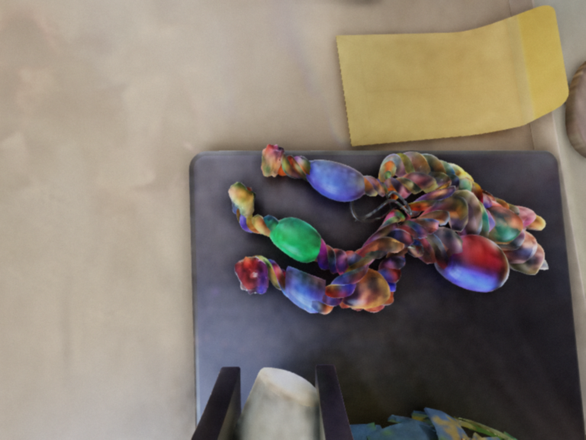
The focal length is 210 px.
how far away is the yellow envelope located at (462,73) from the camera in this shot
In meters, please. 0.155 m
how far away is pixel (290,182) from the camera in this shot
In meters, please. 0.125 m
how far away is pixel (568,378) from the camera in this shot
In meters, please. 0.140 m
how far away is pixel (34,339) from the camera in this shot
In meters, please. 0.121 m
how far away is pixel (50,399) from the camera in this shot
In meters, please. 0.121 m
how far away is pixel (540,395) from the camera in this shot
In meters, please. 0.138 m
